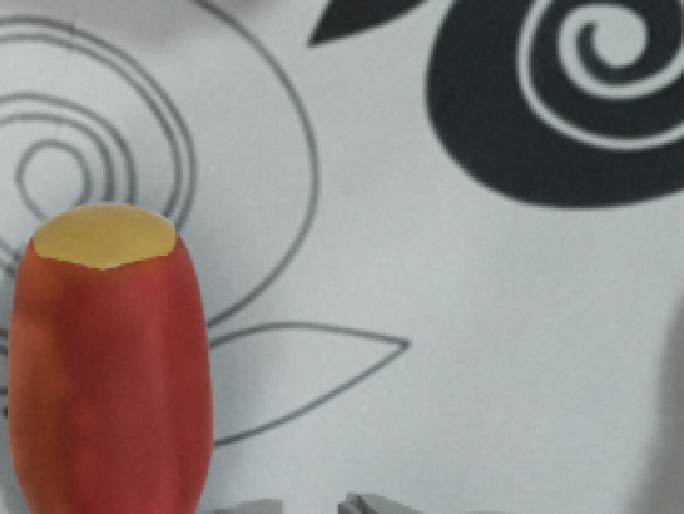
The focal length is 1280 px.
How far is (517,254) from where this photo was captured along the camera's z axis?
0.178 m

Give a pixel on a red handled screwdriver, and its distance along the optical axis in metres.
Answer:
(129, 505), 0.154 metres

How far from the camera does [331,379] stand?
0.180m

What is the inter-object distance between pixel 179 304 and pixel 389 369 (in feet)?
0.132

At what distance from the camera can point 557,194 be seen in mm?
176

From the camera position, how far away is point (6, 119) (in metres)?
0.163

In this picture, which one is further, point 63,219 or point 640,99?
point 640,99

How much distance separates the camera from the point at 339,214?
173 mm

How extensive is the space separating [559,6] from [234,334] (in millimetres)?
60

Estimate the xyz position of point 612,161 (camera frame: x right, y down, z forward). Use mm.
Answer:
(35, -13, 176)

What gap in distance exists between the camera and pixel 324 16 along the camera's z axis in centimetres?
16.5

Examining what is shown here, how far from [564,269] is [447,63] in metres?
0.033

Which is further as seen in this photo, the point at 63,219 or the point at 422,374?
the point at 422,374

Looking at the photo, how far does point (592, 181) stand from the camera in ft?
0.579

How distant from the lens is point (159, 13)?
162 millimetres

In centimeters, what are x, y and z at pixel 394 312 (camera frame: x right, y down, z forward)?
(0.7, 0.8, 17.8)
